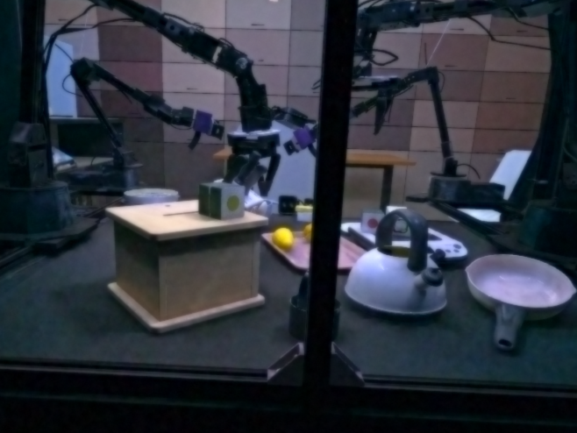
What's the spatial distance between the pan at (520,280) and the spot at (200,328) (centimetres)? Number only.
Answer:
43.8
If you stretched a string from the wooden box at (204,266) straight to the sushi slice at (221,202), how long would it be (centimetres)? Number only.
Answer:
7.5
How much extra distance from the camera does the pan at (520,280) have compared with the sushi slice at (221,202) (centimetres)? Number only.
Answer:
13.1
Find how much deeper the spot at (549,116) is than the spot at (146,242) in this image. Report lengths in centimetres. Number only.
Answer:
61.1
Pick the farther one: the spot at (331,368) or the spot at (7,330).
Answer:
spot at (7,330)
what is distance of the wooden box at (204,266) to the camera
Report lengths in centimetres. Number only.
Answer:
48.3
How far does the camera sit from the spot at (10,71) (centimetres)? Number only.
Answer:
90.4
camera to the spot at (214,404) distance pls
Report lengths in centimetres. Number only.
Answer:
34.9
